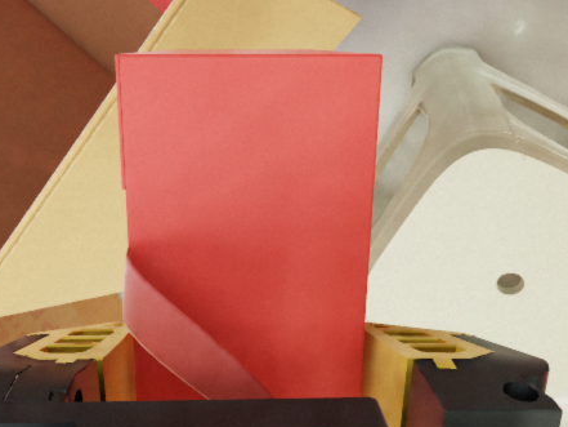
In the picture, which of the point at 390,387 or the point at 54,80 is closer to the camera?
the point at 390,387

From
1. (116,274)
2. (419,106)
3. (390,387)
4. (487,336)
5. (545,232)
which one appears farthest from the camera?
(419,106)

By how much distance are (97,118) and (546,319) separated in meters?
0.464

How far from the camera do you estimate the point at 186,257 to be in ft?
0.459

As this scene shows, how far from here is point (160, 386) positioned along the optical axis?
14.9cm

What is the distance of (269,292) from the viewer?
144mm

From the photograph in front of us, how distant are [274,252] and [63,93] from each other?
66.3 centimetres

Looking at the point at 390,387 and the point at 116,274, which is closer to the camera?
the point at 390,387

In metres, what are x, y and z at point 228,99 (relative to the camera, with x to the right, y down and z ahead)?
(-0.012, -0.025, 0.131)

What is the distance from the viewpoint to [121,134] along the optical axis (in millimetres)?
131

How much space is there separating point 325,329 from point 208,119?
58mm

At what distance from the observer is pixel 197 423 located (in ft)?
0.293

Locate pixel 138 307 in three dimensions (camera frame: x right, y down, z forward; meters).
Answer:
(-0.030, 0.020, 0.122)

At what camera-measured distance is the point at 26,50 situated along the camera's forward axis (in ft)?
2.406

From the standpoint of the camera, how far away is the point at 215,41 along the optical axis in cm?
33.9

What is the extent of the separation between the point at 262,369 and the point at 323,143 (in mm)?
58

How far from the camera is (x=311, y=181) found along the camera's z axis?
13.7cm

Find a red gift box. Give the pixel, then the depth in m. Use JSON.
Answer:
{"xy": [237, 272], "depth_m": 0.142}
